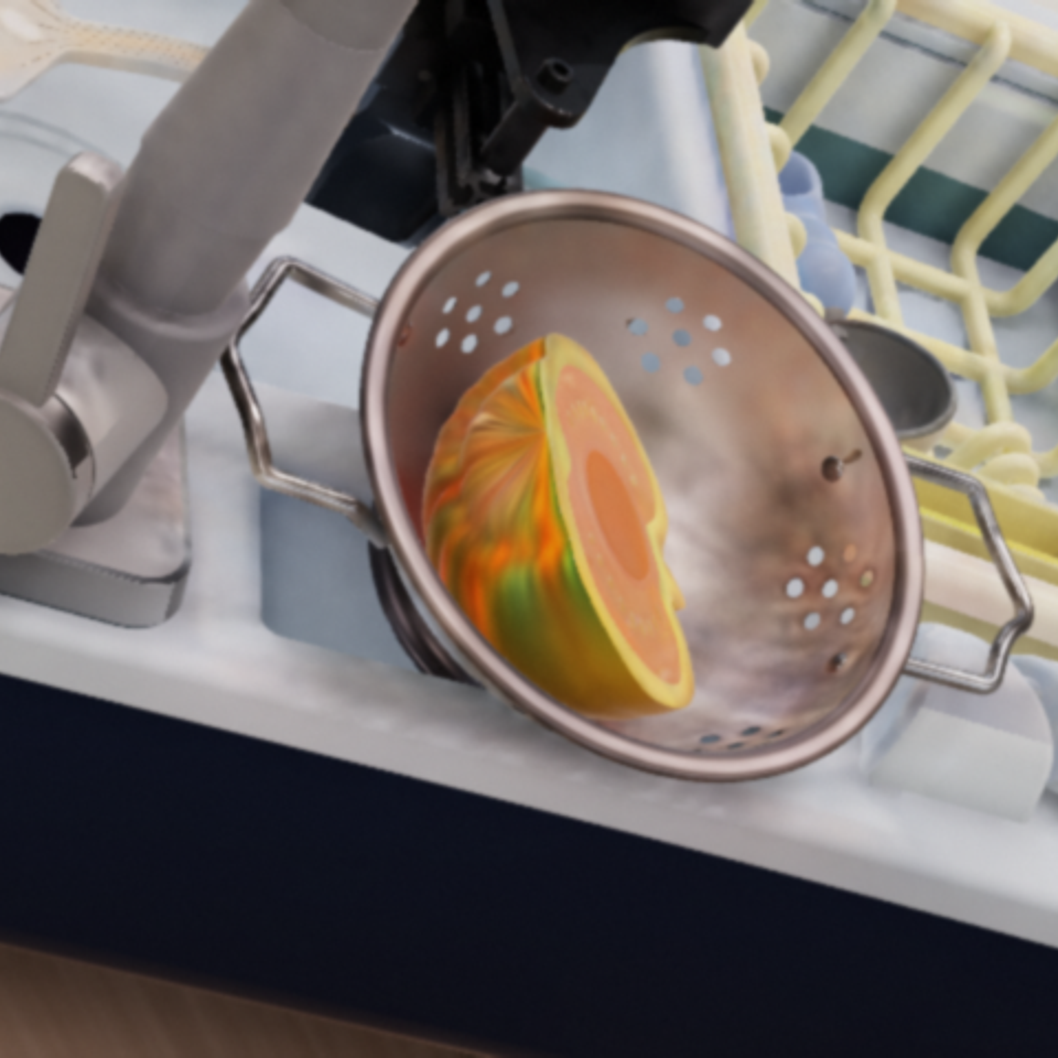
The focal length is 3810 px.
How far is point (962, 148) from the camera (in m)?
0.828
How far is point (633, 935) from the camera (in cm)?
62.0
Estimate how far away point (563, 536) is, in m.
0.552
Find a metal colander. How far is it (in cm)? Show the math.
Location: (719, 444)
Edges: (401, 265), (853, 736)
Apparent size = √((853 - 401)² + (736 - 265)²) = 653 px
Physical size ≈ 9.9 cm
Depth = focal length × physical size / apparent size = 3810 × 9.9 / 653 = 57.8 cm
